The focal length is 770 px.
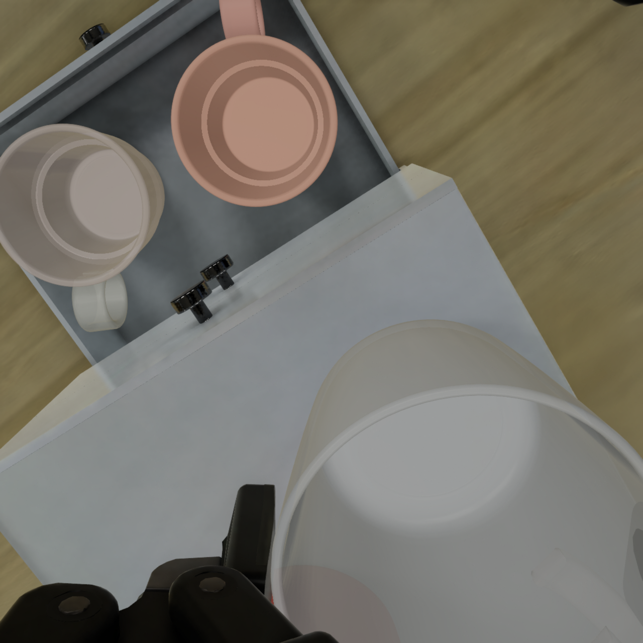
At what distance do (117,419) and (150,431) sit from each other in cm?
1.0

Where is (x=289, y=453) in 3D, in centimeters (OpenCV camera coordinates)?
(-0.9, 3.8, 22.1)

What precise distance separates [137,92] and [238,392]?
19.1 cm

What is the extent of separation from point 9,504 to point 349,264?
12.2 centimetres

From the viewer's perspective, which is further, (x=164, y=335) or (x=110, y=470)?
(x=164, y=335)

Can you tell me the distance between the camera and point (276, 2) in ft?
1.114

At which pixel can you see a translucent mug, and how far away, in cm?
[102, 220], 36.1 cm

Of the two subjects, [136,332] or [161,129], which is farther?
[136,332]

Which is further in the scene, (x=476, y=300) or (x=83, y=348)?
(x=83, y=348)

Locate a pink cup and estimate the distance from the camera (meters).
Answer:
(236, 147), 0.352 meters

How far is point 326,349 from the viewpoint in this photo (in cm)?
21.4

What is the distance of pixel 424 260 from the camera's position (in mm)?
208

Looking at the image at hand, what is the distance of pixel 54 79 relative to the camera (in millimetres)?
302

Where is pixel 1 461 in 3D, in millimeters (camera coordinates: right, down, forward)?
(-92, 40, 223)

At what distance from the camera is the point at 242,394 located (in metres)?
0.217

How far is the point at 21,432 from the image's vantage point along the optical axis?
0.258m

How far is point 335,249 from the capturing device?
20.9 cm

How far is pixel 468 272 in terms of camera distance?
8.19 inches

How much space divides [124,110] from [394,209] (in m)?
0.189
